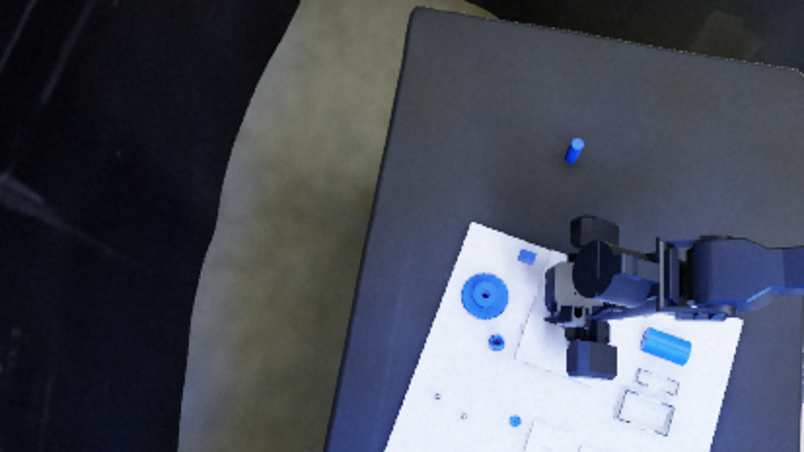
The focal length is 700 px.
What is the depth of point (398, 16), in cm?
184.0
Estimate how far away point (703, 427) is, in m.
0.898
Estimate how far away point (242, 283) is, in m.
1.642
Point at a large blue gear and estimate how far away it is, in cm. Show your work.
Location: (479, 289)
Edge pixels: (461, 297), (510, 297)
Apparent span = 510 - 461 = 49 px
Real span ≈ 6.3 cm
Depth = focal length × real span / apparent span = 700 × 6.3 / 49 = 90.0 cm
